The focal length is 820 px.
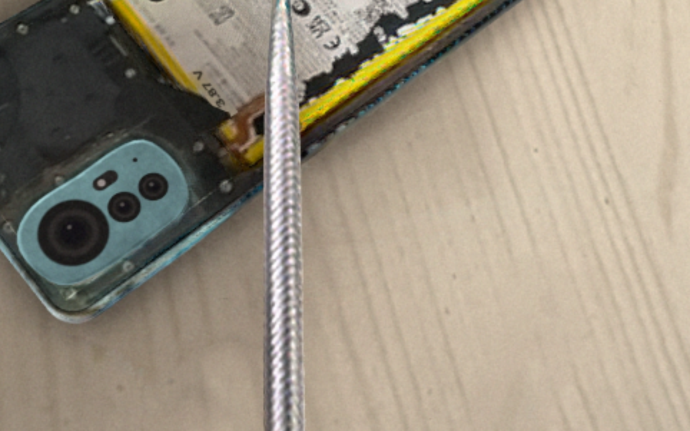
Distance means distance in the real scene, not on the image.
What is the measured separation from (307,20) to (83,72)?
5.9 centimetres

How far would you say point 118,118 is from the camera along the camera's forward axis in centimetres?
19.8

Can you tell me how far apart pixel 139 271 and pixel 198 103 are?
45 mm

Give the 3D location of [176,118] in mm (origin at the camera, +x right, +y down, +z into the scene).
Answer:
(-41, -24, 200)

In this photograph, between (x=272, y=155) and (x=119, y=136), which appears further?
(x=119, y=136)

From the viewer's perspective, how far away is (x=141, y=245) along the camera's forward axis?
187mm

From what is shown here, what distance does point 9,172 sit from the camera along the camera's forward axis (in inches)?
7.43

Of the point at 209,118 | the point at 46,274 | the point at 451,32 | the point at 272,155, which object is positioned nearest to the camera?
the point at 272,155

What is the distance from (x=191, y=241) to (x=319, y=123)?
0.145ft

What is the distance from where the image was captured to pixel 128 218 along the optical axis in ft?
0.62

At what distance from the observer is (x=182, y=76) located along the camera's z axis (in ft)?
0.67

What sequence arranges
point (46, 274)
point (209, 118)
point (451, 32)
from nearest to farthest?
point (46, 274) → point (209, 118) → point (451, 32)

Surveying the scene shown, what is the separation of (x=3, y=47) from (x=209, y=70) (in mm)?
50

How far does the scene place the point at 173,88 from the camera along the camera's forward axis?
0.21 meters

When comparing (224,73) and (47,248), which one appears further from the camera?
(224,73)

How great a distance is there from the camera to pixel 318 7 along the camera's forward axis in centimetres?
21.7

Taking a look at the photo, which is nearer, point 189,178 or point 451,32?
point 189,178

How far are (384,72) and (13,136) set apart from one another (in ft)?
0.31

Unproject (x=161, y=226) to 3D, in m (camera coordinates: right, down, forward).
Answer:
(-0.043, 0.003, 0.189)

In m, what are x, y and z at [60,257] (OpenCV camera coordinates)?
(-0.064, 0.009, 0.183)

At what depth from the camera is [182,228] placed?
0.630ft

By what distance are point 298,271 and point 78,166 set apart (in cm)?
9.8

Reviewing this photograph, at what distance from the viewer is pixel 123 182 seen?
19.1 centimetres
